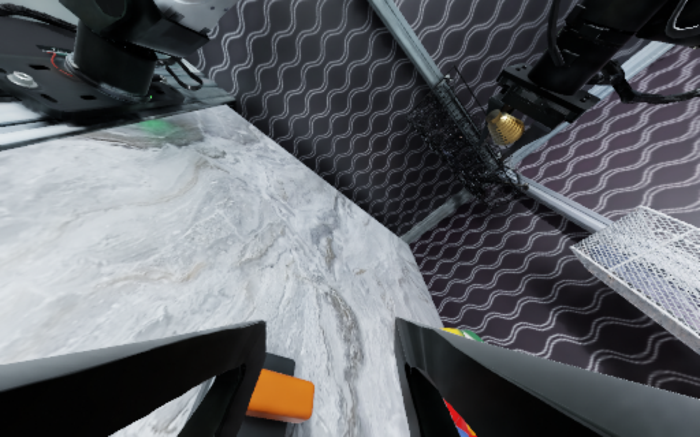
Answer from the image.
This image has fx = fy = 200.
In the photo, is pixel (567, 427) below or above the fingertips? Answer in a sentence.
Pixel (567, 427) appears below the fingertips in the photo.

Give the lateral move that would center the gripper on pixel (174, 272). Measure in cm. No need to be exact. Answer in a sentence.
The horizontal offset in the image from the tool tip to pixel (174, 272) is 16 centimeters to the left.

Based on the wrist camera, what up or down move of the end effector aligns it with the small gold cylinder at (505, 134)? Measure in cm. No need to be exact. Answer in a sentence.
Relative to where the jaws point in the wrist view, the small gold cylinder at (505, 134) is 15 centimeters up.

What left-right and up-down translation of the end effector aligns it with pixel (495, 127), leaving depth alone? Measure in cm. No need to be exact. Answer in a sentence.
In the wrist camera view, aligning the jaws with pixel (495, 127) takes a move of 20 centimeters to the right and 16 centimeters up.

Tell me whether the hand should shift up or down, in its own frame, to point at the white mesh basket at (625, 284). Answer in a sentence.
In the end effector's frame, pointing straight at the white mesh basket at (625, 284) requires the gripper to move down.

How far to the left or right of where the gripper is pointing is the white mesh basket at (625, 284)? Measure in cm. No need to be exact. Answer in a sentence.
The horizontal offset in the image from the tool tip to the white mesh basket at (625, 284) is 38 centimeters to the right.

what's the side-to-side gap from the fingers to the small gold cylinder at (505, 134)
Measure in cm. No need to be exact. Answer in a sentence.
Measured sideways from the fingers, the position of the small gold cylinder at (505, 134) is 21 centimeters to the right.

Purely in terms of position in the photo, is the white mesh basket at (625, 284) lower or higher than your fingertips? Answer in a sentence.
The white mesh basket at (625, 284) is higher in the photo.

